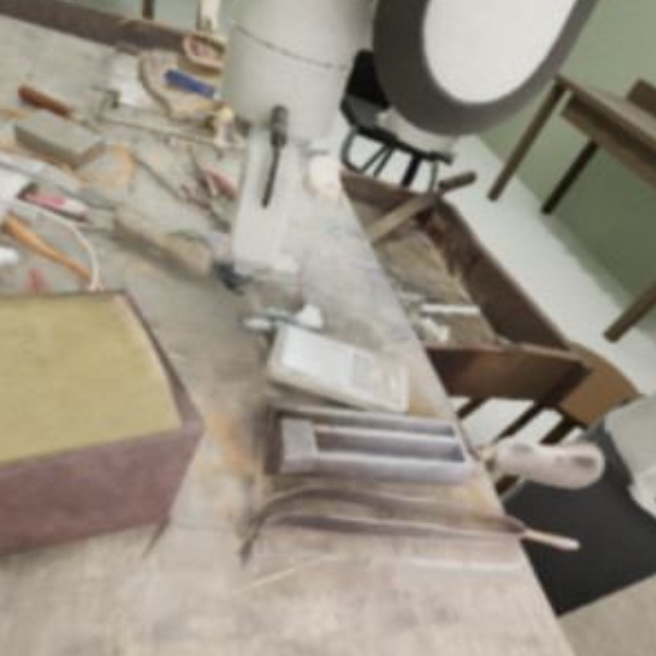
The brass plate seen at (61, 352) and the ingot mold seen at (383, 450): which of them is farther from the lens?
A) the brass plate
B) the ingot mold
B) the ingot mold
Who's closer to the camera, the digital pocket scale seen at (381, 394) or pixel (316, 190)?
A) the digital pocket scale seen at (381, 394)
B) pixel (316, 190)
A) the digital pocket scale seen at (381, 394)
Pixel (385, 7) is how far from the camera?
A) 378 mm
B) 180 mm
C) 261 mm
C) 261 mm
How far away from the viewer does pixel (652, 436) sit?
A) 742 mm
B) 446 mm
B) 446 mm
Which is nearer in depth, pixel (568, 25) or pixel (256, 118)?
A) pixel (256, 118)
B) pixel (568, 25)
B) pixel (568, 25)
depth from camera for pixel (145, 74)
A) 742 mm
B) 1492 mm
A) 742 mm
